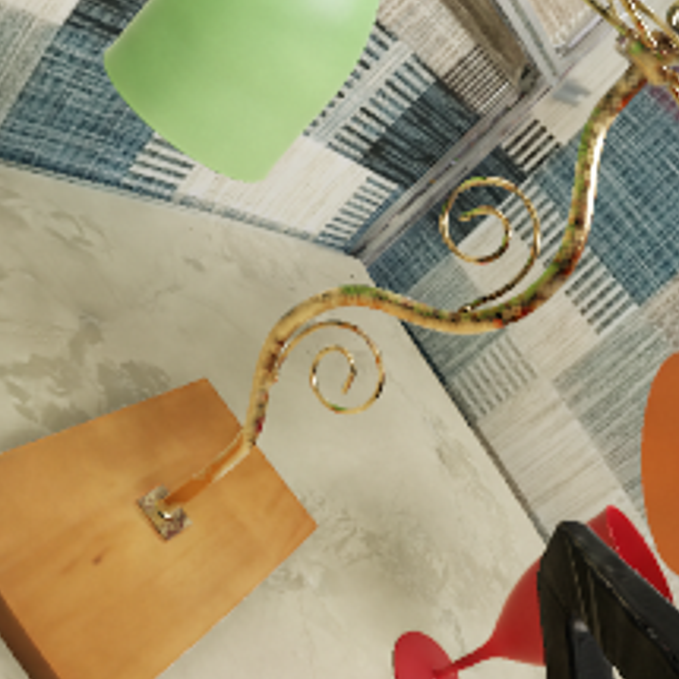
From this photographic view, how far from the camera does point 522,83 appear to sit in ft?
2.632

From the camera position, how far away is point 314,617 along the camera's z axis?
387 millimetres

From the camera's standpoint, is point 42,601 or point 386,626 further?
point 386,626

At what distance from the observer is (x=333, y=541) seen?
45.2 cm

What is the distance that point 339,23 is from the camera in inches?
8.36

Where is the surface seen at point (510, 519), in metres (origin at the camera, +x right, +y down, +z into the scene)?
(0.188, 0.195, 0.710)

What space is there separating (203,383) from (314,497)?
0.389 ft

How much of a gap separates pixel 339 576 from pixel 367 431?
0.183 m

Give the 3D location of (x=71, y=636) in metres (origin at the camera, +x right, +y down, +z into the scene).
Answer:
(-0.103, 0.120, 0.239)

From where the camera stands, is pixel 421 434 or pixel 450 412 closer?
pixel 421 434

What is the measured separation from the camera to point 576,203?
225 millimetres

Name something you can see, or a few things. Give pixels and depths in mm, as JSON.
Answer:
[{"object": "wine glass rack", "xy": [127, 566], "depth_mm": 284}, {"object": "green wine glass", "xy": [232, 33], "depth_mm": 204}, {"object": "red wine glass", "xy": [412, 658], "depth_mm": 422}]

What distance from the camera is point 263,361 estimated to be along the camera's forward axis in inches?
11.23

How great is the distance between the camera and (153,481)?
33.2cm

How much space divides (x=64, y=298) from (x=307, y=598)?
0.789ft

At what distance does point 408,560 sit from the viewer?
507 mm

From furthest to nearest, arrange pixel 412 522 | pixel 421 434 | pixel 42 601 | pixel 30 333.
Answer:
pixel 421 434
pixel 412 522
pixel 30 333
pixel 42 601

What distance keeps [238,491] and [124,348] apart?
0.394 feet
